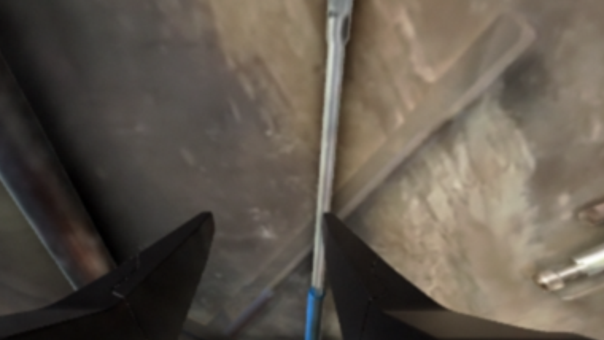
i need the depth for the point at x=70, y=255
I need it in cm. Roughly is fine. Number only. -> 13
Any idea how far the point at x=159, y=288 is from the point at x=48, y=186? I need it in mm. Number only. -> 114
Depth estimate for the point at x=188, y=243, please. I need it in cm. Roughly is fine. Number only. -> 8
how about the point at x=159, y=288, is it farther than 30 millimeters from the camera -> yes
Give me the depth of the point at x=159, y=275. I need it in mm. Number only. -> 65
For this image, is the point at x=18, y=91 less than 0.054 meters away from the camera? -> no
